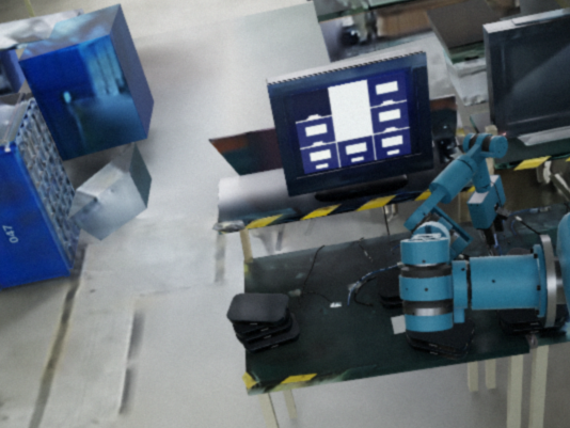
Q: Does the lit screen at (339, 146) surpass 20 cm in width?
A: yes
